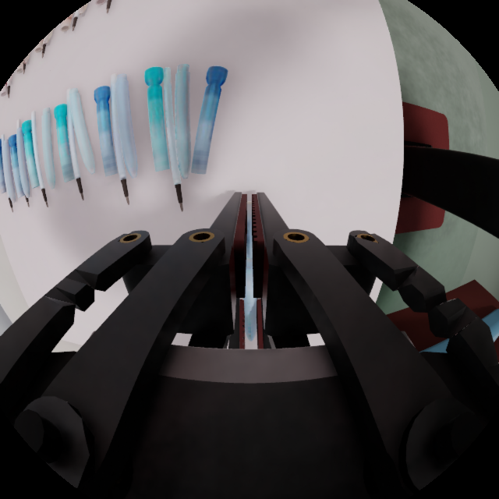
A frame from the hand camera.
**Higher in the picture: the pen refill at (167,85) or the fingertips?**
the pen refill at (167,85)

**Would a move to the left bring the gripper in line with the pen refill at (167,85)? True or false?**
true

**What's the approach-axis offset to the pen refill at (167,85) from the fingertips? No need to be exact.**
2 cm

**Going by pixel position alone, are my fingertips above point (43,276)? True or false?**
true

